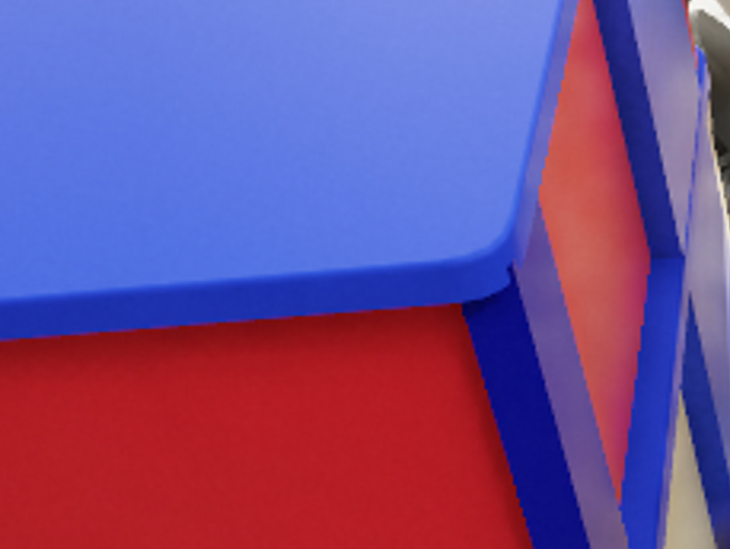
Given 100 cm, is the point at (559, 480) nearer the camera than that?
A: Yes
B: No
A
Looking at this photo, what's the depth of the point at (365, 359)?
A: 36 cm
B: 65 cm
B
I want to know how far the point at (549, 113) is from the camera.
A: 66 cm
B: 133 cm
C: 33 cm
A
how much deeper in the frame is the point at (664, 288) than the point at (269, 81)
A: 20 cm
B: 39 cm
A
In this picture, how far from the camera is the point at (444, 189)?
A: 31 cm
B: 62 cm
B
